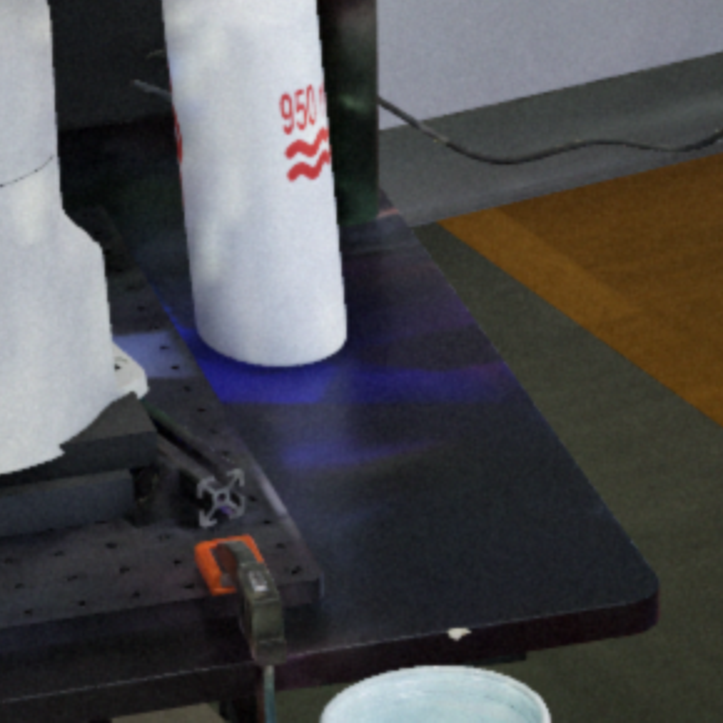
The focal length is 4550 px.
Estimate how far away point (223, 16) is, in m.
2.281
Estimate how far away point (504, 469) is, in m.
2.236
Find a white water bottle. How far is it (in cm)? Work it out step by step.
Location: (250, 76)
Opposite edges: (180, 169), (328, 154)
Apparent size = sqrt((328 - 180)^2 + (169 - 154)^2) = 149 px
Real size ≈ 7.8 cm
Distance = focal length * real size / apparent size = 4550 * 7.8 / 149 = 238.2 cm
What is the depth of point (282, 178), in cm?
231.1
